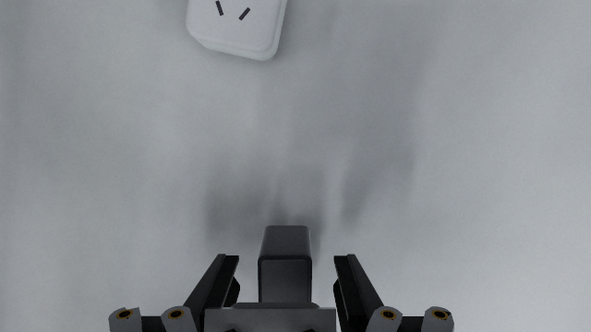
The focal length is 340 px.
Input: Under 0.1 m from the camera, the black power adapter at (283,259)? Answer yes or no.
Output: no
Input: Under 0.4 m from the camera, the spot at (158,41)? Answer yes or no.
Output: yes
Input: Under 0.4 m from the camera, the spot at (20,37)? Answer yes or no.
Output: yes
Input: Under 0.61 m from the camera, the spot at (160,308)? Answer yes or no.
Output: yes
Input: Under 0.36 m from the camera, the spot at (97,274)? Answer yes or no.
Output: yes
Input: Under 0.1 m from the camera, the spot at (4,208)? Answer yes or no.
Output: no
